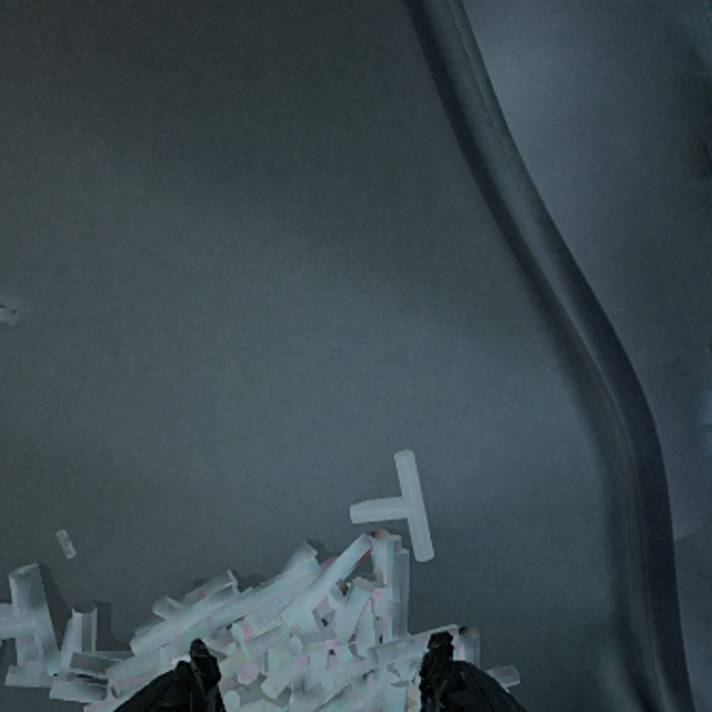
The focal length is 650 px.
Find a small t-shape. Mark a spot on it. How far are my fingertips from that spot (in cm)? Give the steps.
Where the fingertips would meet: pixel (328, 698), depth ≈ 7.4 cm
Small t-shape: pixel (415, 511), depth ≈ 10.5 cm
Forward = object depth - fingertip depth = 10.5 - 7.4 = 3.1 cm
Right of the fingertips ≈ 1.3 cm
Down from the fingertips ≈ -1.6 cm
Straight-line distance = √(forward² + right² + down²) = √(3.1² + 1.3² + (-1.6)²) = 3.7 cm
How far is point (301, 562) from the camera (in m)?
0.106
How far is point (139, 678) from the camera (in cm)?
10.6
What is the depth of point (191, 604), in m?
0.108
